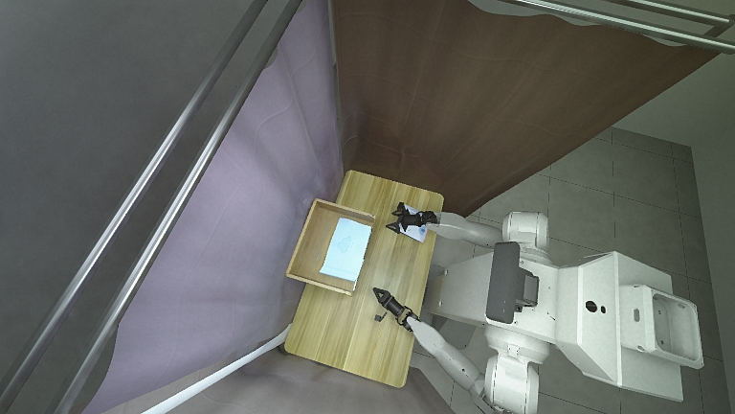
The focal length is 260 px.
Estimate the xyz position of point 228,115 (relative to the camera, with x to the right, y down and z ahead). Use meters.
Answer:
(-0.223, -0.147, 0.411)

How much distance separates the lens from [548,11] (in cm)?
53.9

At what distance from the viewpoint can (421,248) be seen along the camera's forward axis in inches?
56.35

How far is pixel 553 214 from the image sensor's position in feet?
7.63

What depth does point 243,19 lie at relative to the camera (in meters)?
0.48

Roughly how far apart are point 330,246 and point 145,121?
84.6 cm

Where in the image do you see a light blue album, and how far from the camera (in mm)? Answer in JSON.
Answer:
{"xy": [344, 237], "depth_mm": 1086}

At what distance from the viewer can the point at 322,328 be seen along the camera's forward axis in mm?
1282

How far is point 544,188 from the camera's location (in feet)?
7.90

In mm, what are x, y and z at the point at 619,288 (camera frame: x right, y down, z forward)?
(542, 176, 550)

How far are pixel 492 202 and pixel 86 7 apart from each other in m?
2.57

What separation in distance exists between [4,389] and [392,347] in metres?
1.22

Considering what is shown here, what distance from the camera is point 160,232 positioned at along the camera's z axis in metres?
0.35

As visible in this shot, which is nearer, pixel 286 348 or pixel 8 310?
pixel 8 310

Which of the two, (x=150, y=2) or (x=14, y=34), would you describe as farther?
(x=150, y=2)

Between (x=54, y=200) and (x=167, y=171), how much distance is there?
38.4 cm

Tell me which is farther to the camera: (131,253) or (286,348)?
(286,348)

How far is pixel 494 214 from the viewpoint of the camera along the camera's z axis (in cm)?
230.6
